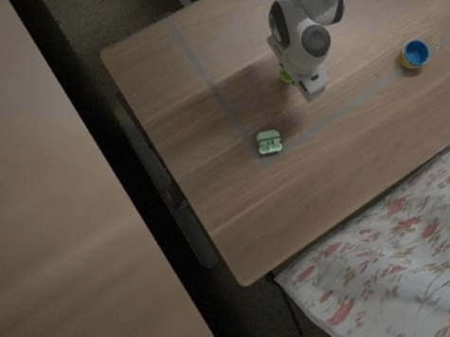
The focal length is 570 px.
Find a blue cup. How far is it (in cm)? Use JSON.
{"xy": [416, 47], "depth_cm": 167.6}
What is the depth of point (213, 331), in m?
2.269
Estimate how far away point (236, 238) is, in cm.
146.3
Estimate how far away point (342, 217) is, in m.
1.538
